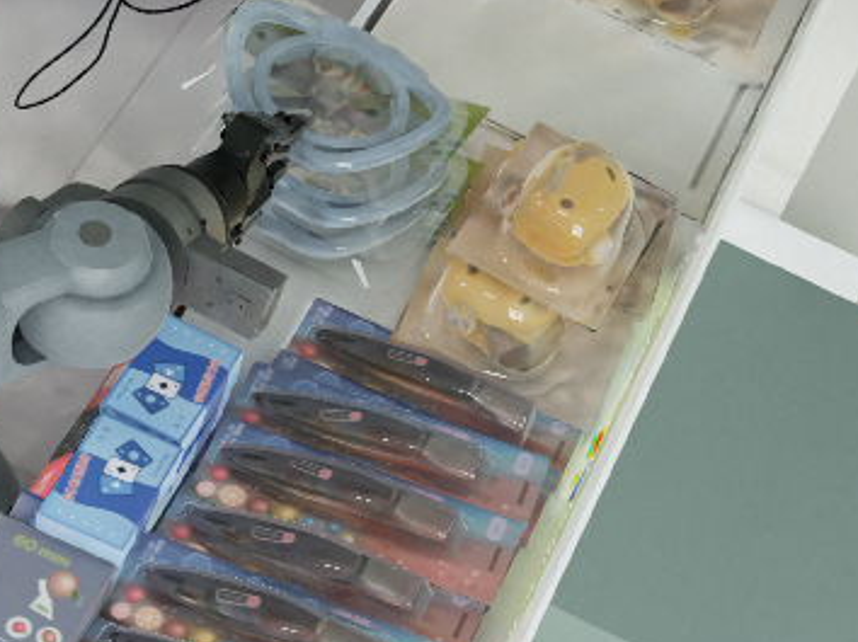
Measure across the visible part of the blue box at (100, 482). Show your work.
Actual size ≈ 6.2 cm
Edges: (68, 463), (152, 513)
Size in pixels = √((152 - 68)² + (513 - 463)²) = 98 px
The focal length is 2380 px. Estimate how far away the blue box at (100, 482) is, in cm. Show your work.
Distance = focal length · actual size / size in pixels = 2380 · 6.2 / 98 = 150.6 cm
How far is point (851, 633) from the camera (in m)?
1.63
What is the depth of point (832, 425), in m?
1.73
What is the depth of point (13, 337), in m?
1.38
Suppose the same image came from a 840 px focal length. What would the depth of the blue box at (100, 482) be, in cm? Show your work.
Distance = focal length · actual size / size in pixels = 840 · 6.2 / 98 = 53.1 cm
